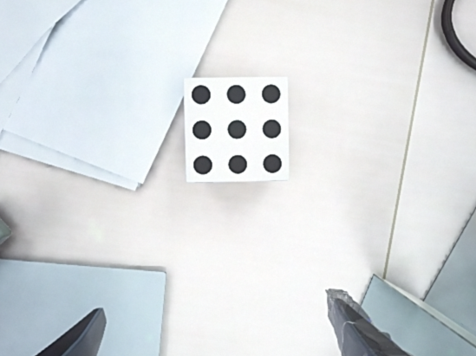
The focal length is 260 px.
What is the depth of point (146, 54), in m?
0.187
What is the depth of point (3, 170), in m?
0.189
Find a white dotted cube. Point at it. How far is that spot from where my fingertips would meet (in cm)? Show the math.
Where the fingertips would meet: at (220, 311), depth ≈ 9.8 cm
White dotted cube: at (254, 127), depth ≈ 13.9 cm
Forward = object depth - fingertip depth = 13.9 - 9.8 = 4.1 cm
Right of the fingertips ≈ 1.5 cm
Down from the fingertips ≈ -7.9 cm
Distance = √(forward² + right² + down²) = √(4.1² + 1.5² + (-7.9)²) = 9.0 cm
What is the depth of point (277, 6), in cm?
19.4
